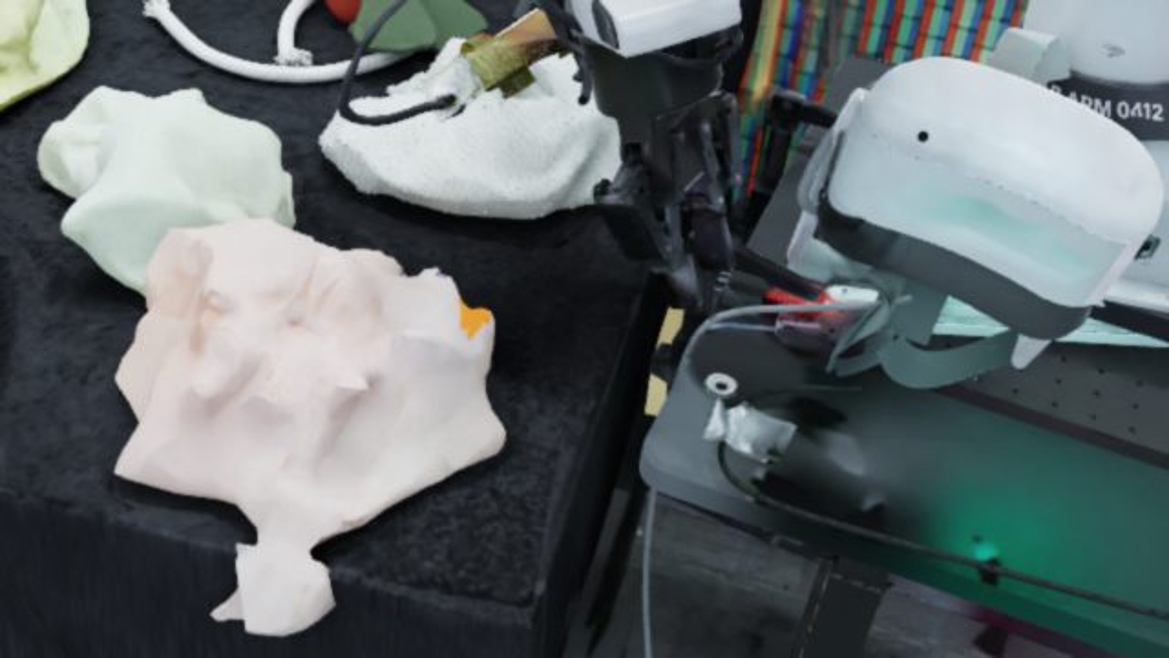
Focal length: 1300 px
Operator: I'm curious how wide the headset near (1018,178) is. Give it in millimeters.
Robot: Probably around 211 mm.
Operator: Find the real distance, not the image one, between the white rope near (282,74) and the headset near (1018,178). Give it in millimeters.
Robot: Roughly 578 mm.
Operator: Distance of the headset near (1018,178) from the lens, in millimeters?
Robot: The depth is 669 mm.
